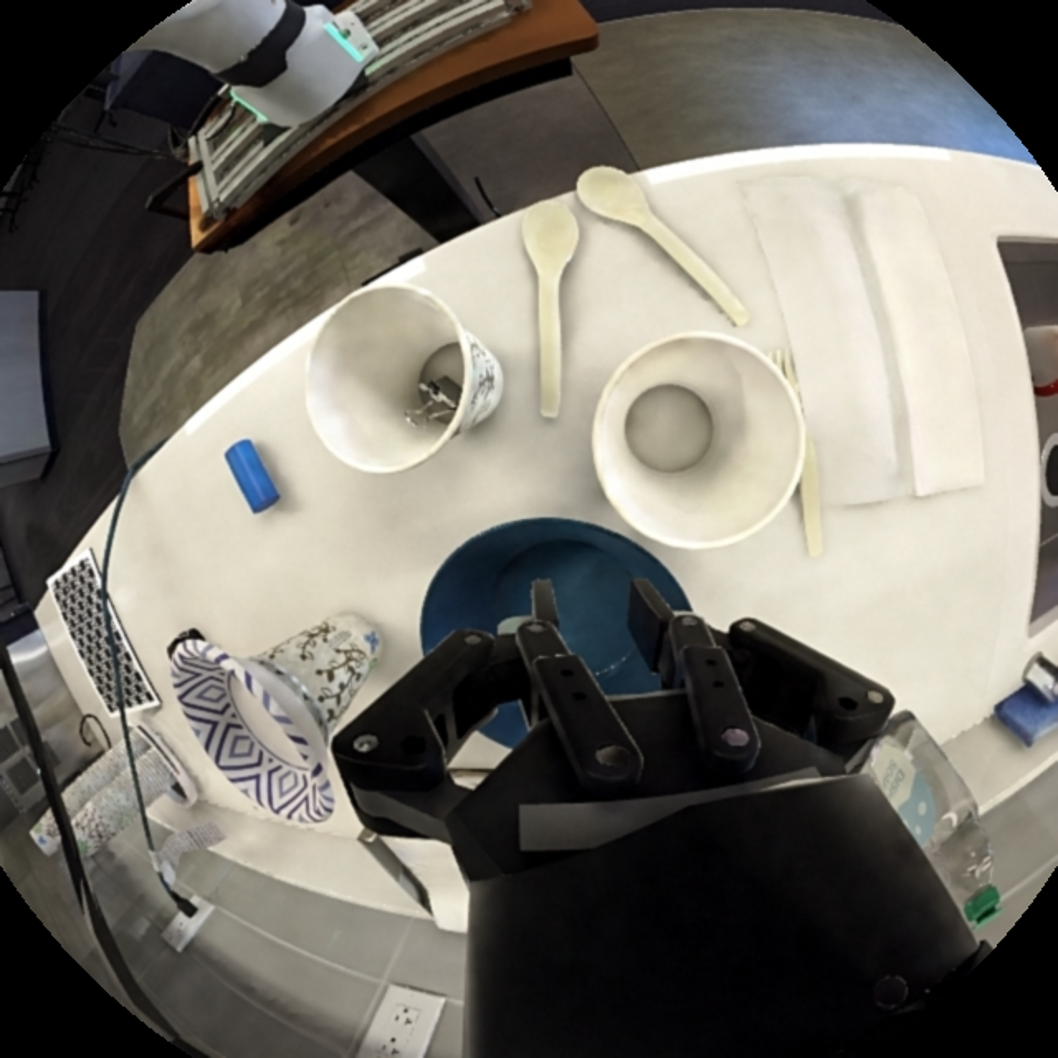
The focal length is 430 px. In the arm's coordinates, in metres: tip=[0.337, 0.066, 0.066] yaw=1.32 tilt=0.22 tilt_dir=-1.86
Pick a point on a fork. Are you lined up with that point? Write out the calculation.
Fork: pixel (812, 511)
Where the gripper would land: (598, 538)
Offset right in the image ≈ 0.151 m
Offset up in the image ≈ 0.017 m
Image right, in the arm's axes = (cos(yaw), sin(yaw)) = (cos(1.32), sin(1.32)) = (0.248, 0.969)
Image up, in the arm's axes = (-sin(yaw), cos(yaw)) = (-0.969, 0.248)
Move = offset right * image right + offset up * image up = 0.151 * (0.248, 0.969) + 0.017 * (-0.969, 0.248) = (0.021, 0.151) m
Goal = tip + move = (0.337, 0.066) + (0.021, 0.151) = (0.358, 0.217) m
Length of the move = sqrt(0.021^2 + 0.151^2) = 0.152 m
Lined up (within 0.02 m)? 0.152 >= 0.02, so no
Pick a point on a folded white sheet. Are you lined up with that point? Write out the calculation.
Folded white sheet: pixel (898, 290)
Where the gripper would land: (598, 538)
Offset right in the image ≈ 0.220 m
Offset up in the image ≈ 0.185 m
Image right, in the arm's axes = (cos(yaw), sin(yaw)) = (cos(1.32), sin(1.32)) = (0.248, 0.969)
Image up, in the arm's axes = (-sin(yaw), cos(yaw)) = (-0.969, 0.248)
Move = offset right * image right + offset up * image up = 0.220 * (0.248, 0.969) + 0.185 * (-0.969, 0.248) = (-0.125, 0.259) m
Goal = tip + move = (0.337, 0.066) + (-0.125, 0.259) = (0.212, 0.325) m
Length of the move = sqrt((-0.125)^2 + 0.259^2) = 0.288 m
Lined up (within 0.02 m)? 0.288 >= 0.02, so no
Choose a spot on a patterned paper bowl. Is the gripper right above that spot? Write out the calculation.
Patterned paper bowl: pixel (217, 693)
Where the gripper would land: (598, 538)
Offset right in the image ≈ -0.260 m
Offset up in the image ≈ -0.111 m
Image right, in the arm's axes = (cos(yaw), sin(yaw)) = (cos(1.32), sin(1.32)) = (0.248, 0.969)
Image up, in the arm's axes = (-sin(yaw), cos(yaw)) = (-0.969, 0.248)
Move = offset right * image right + offset up * image up = -0.260 * (0.248, 0.969) + (-0.111) * (-0.969, 0.248) = (0.043, -0.279) m
Goal = tip + move = (0.337, 0.066) + (0.043, -0.279) = (0.380, -0.213) m
Length of the move = sqrt(0.043^2 + (-0.279)^2) = 0.282 m
Lined up (within 0.02 m)? 0.282 >= 0.02, so no
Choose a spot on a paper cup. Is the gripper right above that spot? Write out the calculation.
Paper cup: pixel (359, 344)
Where the gripper would land: (598, 538)
Offset right in the image ≈ -0.127 m
Offset up in the image ≈ 0.113 m
Image right, in the arm's axes = (cos(yaw), sin(yaw)) = (cos(1.32), sin(1.32)) = (0.248, 0.969)
Image up, in the arm's axes = (-sin(yaw), cos(yaw)) = (-0.969, 0.248)
Move = offset right * image right + offset up * image up = -0.127 * (0.248, 0.969) + 0.113 * (-0.969, 0.248) = (-0.141, -0.095) m
Goal = tip + move = (0.337, 0.066) + (-0.141, -0.095) = (0.196, -0.029) m
Length of the move = sqrt((-0.141)^2 + (-0.095)^2) = 0.170 m
Lined up (within 0.02 m)? 0.170 >= 0.02, so no
